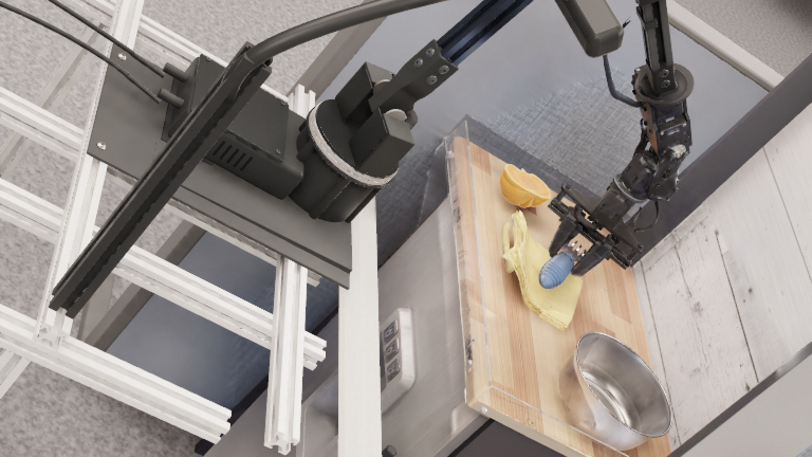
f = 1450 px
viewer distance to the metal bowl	5 ft
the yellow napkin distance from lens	5 ft
